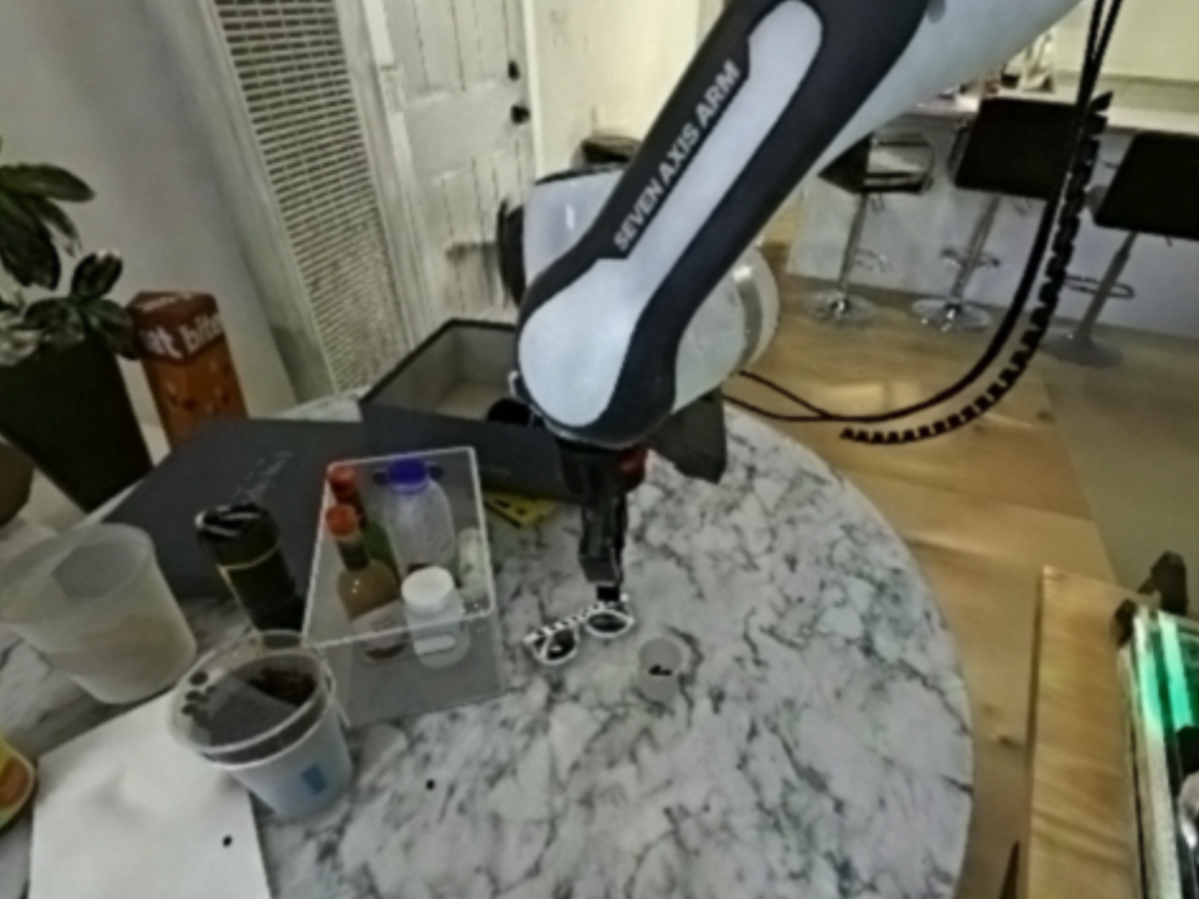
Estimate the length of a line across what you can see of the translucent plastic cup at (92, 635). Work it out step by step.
Physical size ≈ 16.4 cm
Edges: (49, 536), (122, 702)
Size in pixels = sqrt((122 - 49)^2 + (702 - 536)^2) = 181 px
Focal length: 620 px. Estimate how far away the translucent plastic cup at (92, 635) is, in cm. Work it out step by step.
Depth = focal length * physical size / size in pixels = 620 * 16.4 / 181 = 56.2 cm
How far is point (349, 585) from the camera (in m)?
0.565
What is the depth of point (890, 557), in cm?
79.3
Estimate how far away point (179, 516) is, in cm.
72.9
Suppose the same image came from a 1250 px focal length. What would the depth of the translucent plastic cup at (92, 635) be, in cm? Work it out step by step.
Depth = focal length * physical size / size in pixels = 1250 * 16.4 / 181 = 113.3 cm
